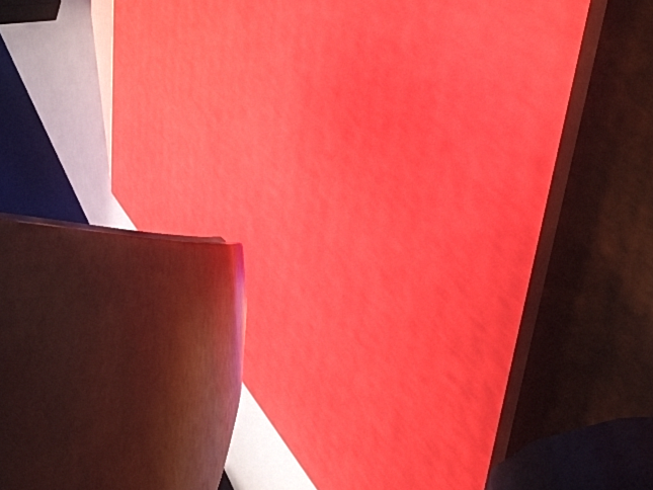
Comparing how far pixel [75, 141] and pixel [647, 216] are from the camera, the farther is pixel [75, 141].
From the lens, pixel [519, 355] is about 15.1 cm away.
Subtracting the depth of pixel [497, 116] from that of pixel [194, 107] gives 9.4 cm.
Judging by eye, pixel [67, 11] is 56.2 cm from the camera.
From where the picture was taken, pixel [83, 154] is about 57.4 cm away.
